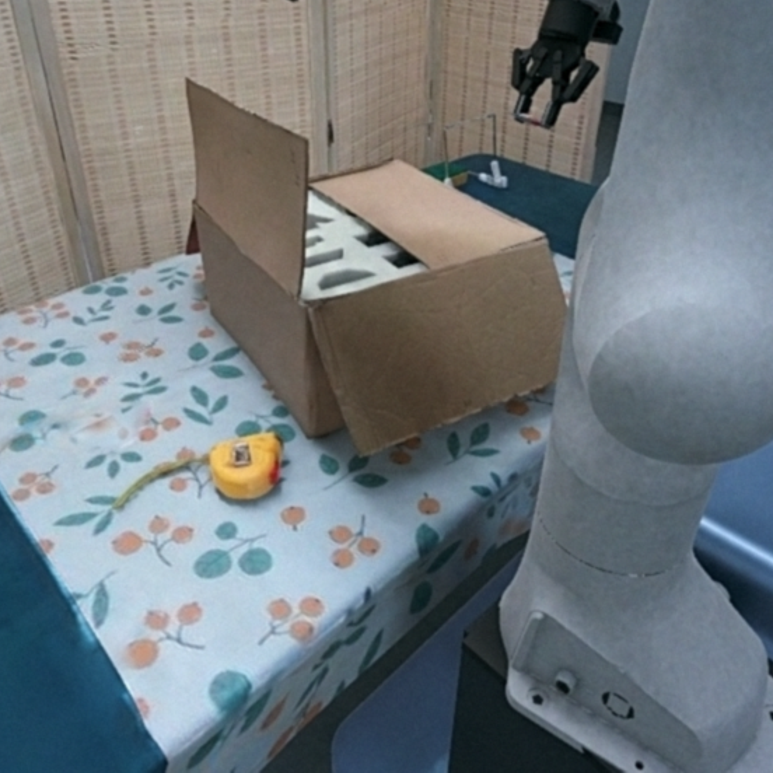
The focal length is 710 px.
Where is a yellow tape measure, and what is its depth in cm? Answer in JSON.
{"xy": [256, 458], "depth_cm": 72.9}
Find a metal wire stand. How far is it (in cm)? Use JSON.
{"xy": [502, 184], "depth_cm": 146.4}
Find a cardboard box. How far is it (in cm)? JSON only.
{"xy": [373, 381], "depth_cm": 72.4}
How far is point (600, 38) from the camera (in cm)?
105.5
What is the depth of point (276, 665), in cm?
57.7
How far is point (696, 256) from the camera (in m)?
0.319
